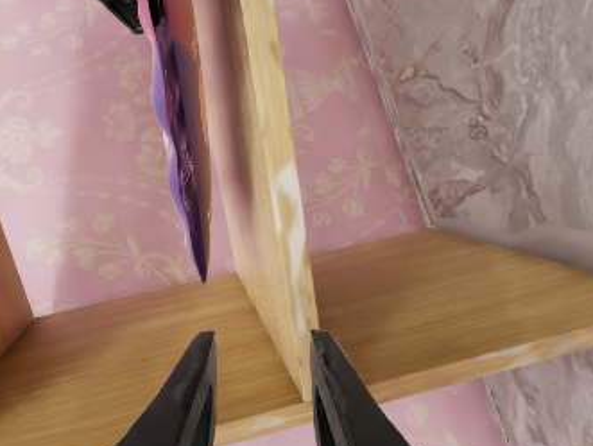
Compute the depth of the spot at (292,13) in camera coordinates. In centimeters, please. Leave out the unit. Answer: 49.1
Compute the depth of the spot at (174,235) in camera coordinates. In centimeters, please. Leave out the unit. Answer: 37.8
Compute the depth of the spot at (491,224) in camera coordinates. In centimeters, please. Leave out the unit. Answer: 34.3
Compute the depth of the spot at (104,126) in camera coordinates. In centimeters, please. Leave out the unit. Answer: 39.0
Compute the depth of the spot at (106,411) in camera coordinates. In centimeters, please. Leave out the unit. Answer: 16.8
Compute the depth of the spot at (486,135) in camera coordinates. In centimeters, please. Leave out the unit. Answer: 33.1
